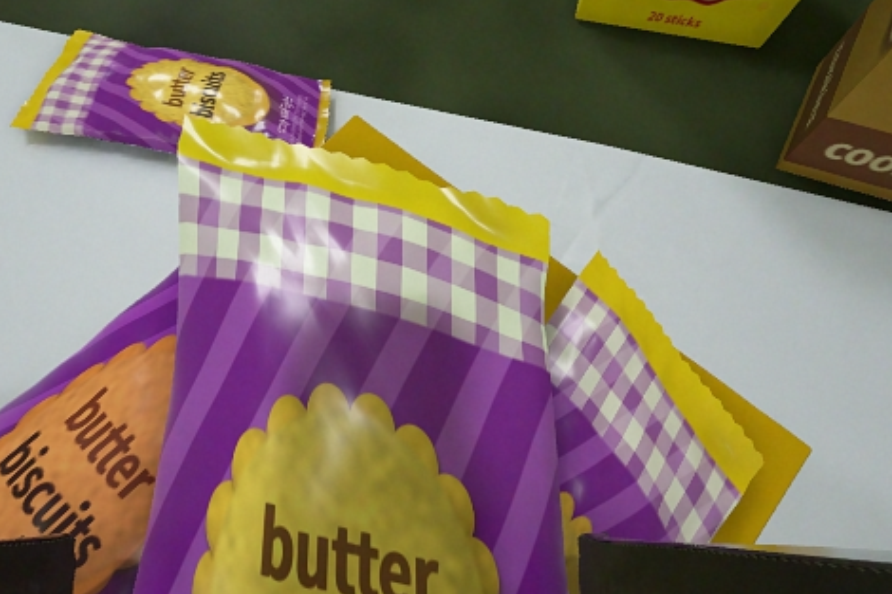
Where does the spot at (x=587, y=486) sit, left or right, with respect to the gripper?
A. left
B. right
B
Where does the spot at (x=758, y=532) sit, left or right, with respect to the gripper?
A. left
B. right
B
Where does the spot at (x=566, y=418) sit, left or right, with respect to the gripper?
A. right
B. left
A
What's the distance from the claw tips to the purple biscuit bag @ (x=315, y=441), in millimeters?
24 mm.
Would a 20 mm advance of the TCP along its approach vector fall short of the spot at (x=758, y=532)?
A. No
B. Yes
B
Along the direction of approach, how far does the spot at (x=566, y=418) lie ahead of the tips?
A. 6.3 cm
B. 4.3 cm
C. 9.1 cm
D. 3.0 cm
D
